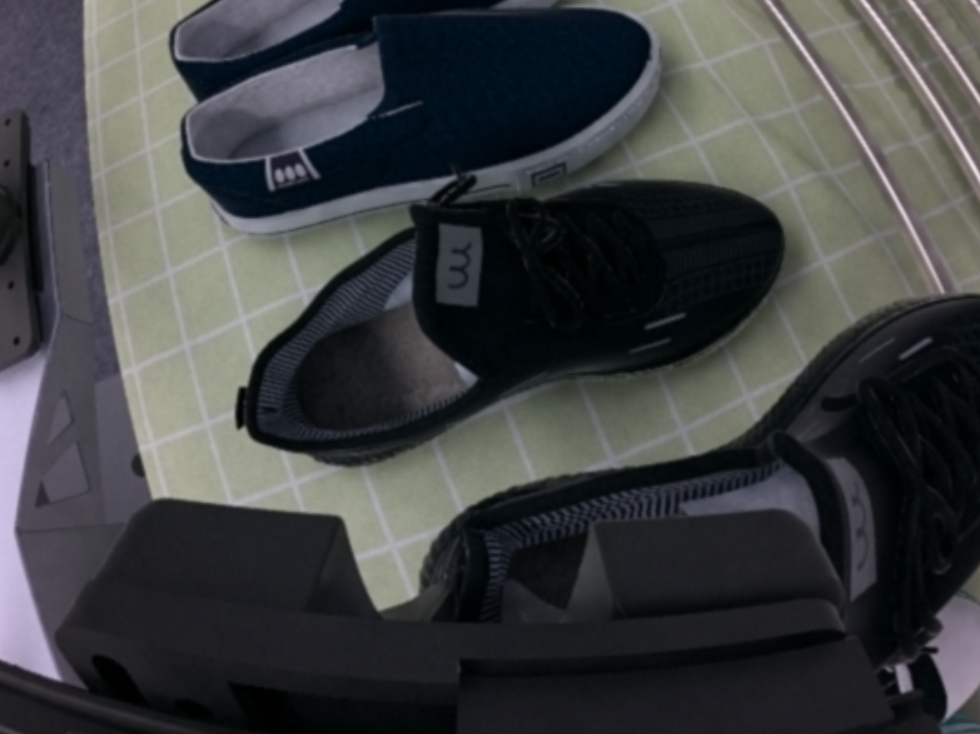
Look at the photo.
Is the gripper pointing at the black sneaker at x=594, y=275 tightly enough, meaning within 2 cm? (yes/no) -> No.
What tool-frame translation puts the tip on the dark blue slip-on shoe at x=534, y=88? -> Right 2.4 cm / up 10.1 cm / forward 20.8 cm.
fingertips to the black sneaker at x=594, y=275, forward component along the approach axis only? -> 12.5 cm.
